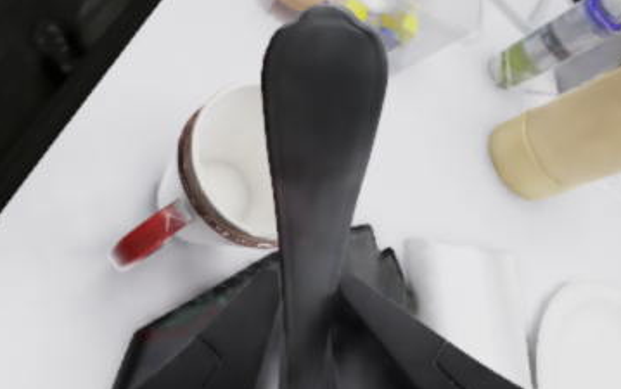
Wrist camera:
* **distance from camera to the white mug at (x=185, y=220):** 0.27 metres
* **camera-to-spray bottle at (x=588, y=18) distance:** 0.50 metres
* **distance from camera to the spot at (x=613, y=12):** 0.49 metres
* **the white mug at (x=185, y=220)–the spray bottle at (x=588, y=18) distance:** 0.46 metres
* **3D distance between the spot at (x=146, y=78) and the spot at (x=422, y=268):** 0.28 metres
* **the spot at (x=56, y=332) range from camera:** 0.31 metres
